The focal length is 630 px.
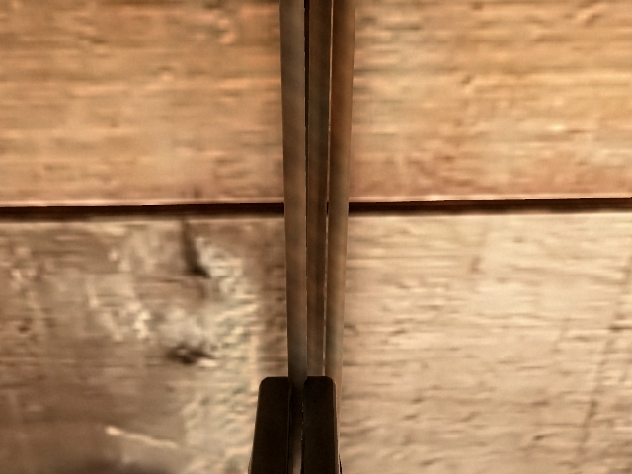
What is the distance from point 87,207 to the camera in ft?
0.435

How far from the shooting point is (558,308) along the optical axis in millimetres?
141

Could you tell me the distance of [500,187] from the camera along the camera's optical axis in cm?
12.8

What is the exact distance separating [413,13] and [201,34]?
38 mm

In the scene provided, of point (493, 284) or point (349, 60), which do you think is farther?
point (493, 284)

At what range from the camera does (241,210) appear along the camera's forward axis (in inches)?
5.12

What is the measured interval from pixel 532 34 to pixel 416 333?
6.7 cm

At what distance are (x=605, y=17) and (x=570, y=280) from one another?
55mm

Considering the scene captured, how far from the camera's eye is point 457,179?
12.7 centimetres

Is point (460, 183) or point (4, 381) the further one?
point (4, 381)

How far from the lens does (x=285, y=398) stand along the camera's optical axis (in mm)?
117

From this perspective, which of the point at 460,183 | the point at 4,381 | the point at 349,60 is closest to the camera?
the point at 349,60

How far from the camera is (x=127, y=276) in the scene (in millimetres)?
136

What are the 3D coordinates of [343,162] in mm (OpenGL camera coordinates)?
(5, 13, -111)

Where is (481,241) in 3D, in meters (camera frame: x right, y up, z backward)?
(0.035, -0.001, -0.133)

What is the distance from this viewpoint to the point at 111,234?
131 mm

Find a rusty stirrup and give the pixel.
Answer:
[297,160]

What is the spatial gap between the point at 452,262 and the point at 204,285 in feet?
0.176
